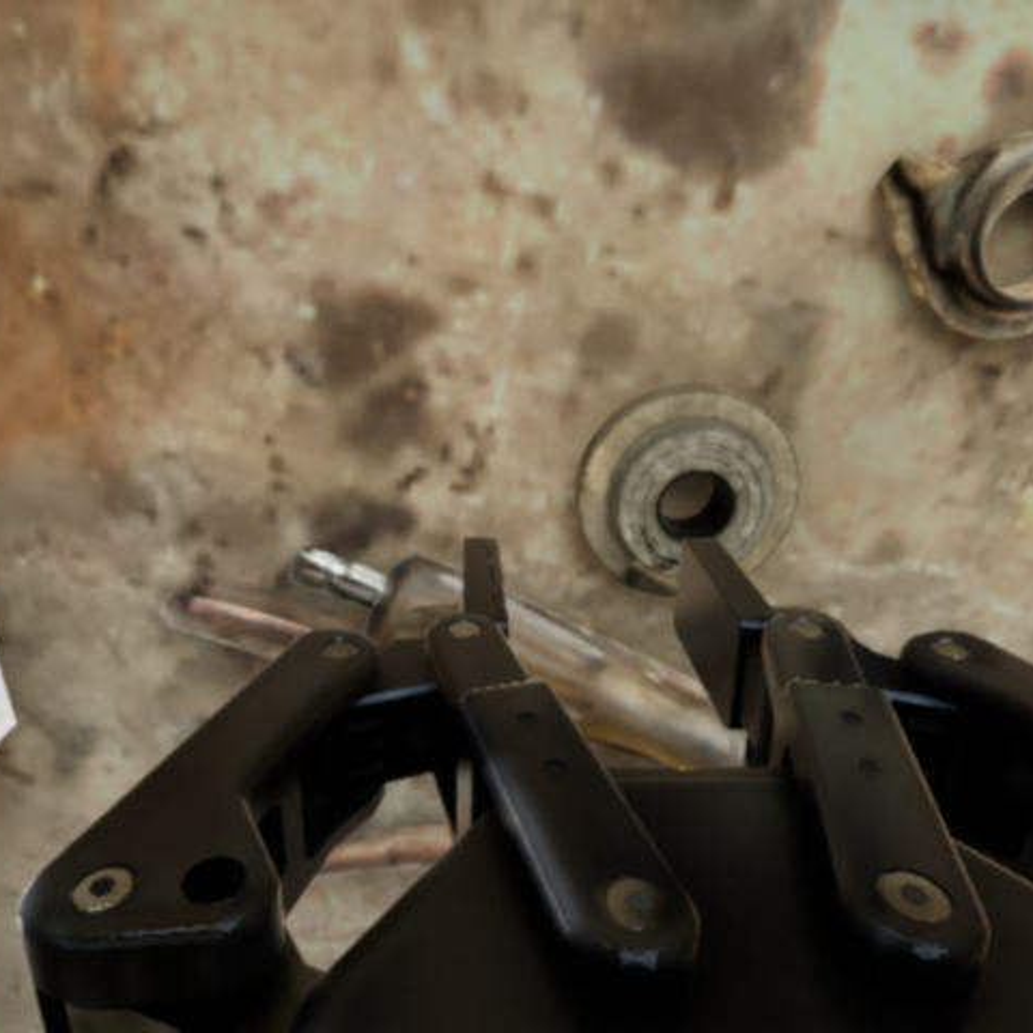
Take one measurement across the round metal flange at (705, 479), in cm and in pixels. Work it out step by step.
Physical size ≈ 5.8 cm
Edge pixels: (576, 518), (795, 453)
Size in pixels = sqrt((795 - 576)^2 + (518 - 453)^2) = 228 px
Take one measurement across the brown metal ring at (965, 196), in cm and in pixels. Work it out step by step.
Physical size ≈ 4.6 cm
Edge pixels: (995, 140), (1023, 335)
Size in pixels = sqrt((1023 - 995)^2 + (335 - 140)^2) = 197 px
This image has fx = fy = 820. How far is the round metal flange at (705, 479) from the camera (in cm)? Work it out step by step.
Depth = focal length * physical size / size in pixels = 820 * 5.8 / 228 = 20.9 cm
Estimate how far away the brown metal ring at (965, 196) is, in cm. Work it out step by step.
Depth = focal length * physical size / size in pixels = 820 * 4.6 / 197 = 19.1 cm
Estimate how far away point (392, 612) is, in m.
0.20
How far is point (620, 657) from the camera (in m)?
0.22
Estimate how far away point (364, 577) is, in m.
0.21
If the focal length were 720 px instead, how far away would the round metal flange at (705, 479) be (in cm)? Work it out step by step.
Depth = focal length * physical size / size in pixels = 720 * 5.8 / 228 = 18.3 cm
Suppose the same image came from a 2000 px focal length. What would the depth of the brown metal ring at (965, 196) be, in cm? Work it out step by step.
Depth = focal length * physical size / size in pixels = 2000 * 4.6 / 197 = 46.7 cm
